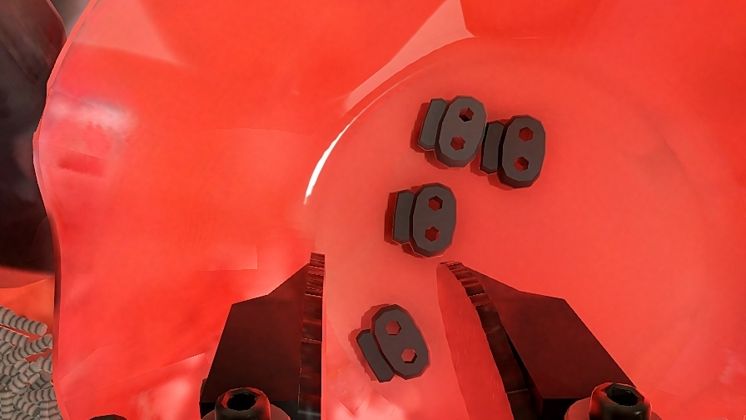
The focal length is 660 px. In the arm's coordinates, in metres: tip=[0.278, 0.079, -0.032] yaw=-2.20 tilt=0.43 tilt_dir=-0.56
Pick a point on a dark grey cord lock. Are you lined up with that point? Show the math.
Dark grey cord lock: pixel (411, 208)
Where the gripper would land: (372, 283)
Error right in the picture ≈ 0.011 m
Error up in the picture ≈ 0.022 m
Picture right, in the arm's axes = (cos(yaw), sin(yaw)) = (cos(-2.20), sin(-2.20)) = (-0.589, -0.808)
Picture up, in the arm's axes = (-sin(yaw), cos(yaw)) = (0.808, -0.589)
Move = error right × picture right + error up × picture up = 0.011 × (-0.589, -0.808) + 0.022 × (0.808, -0.589) = (0.011, -0.022) m
Goal = tip + move = (0.278, 0.079) + (0.011, -0.022) = (0.289, 0.057) m
Length of the move = √(0.011² + (-0.022)²) = 0.025 m
Lined up (within 0.02 m)? 0.025 ≥ 0.02, so no
